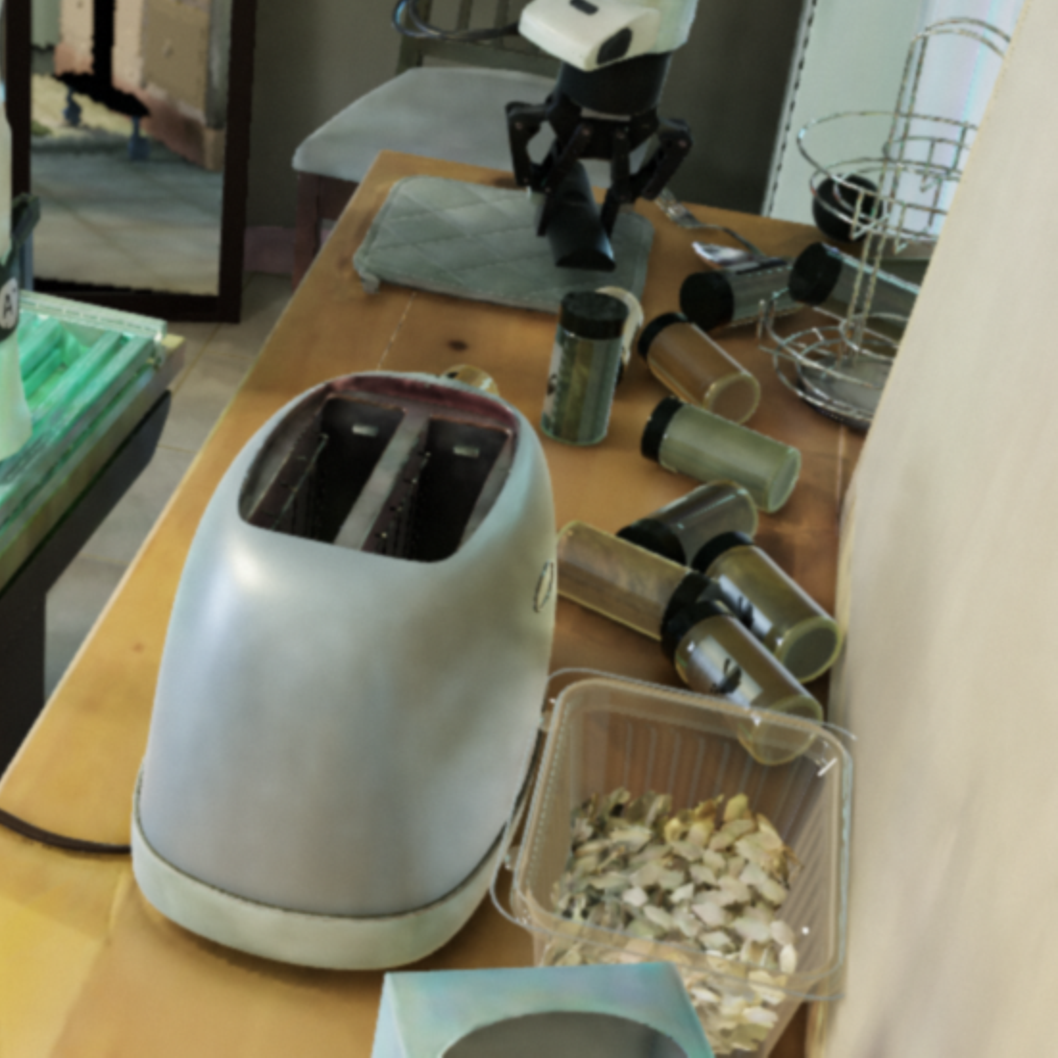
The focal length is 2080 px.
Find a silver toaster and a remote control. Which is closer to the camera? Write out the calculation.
Silver toaster: at (386, 613), depth ≈ 83.8 cm
Remote control: at (584, 252), depth ≈ 151.0 cm
Depths: 83.8 < 151.0
Closer: silver toaster
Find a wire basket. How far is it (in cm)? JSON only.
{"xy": [830, 386], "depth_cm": 142.9}
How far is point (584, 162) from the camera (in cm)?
284.6
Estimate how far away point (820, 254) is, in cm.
143.6
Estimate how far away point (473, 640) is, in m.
0.861
